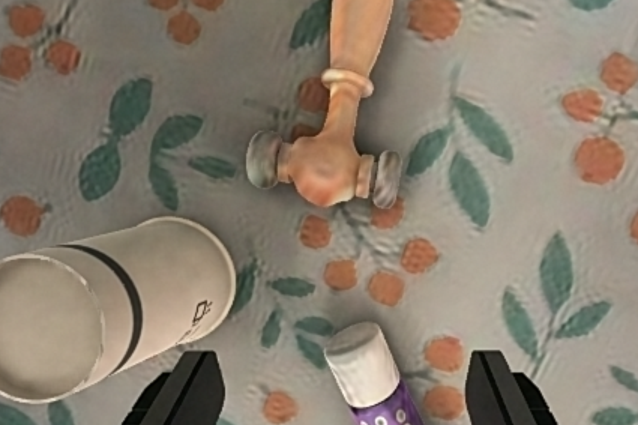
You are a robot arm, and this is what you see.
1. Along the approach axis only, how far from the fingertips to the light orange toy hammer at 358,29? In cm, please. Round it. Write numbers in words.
twelve centimetres
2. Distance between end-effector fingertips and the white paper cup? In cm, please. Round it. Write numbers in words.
nine centimetres
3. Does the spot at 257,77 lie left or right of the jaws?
left
